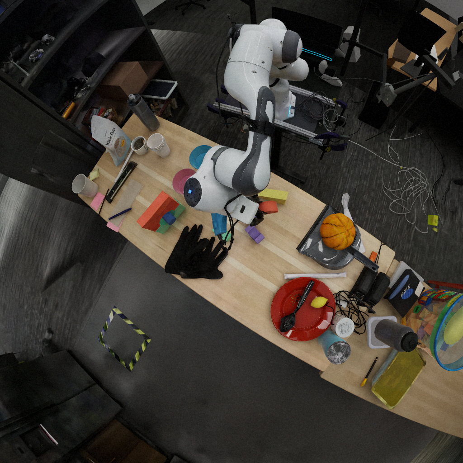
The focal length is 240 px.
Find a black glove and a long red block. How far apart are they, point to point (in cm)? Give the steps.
Black glove: at (187, 243), depth ≈ 96.3 cm
Long red block: at (148, 218), depth ≈ 81.3 cm
Gap in the image plane ≈ 15.5 cm
Depth gap = 96.3 - 81.3 = 15.0 cm
Total distance = √(gap in the image plane² + depth gap²) = √(15.5² + 15.0²) = 21.6 cm
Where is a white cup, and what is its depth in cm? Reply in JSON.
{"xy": [86, 187], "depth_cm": 98.8}
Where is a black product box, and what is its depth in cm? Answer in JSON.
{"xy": [402, 295], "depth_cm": 76.1}
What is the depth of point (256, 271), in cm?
91.9
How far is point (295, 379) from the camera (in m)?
1.66
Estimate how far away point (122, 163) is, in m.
1.09
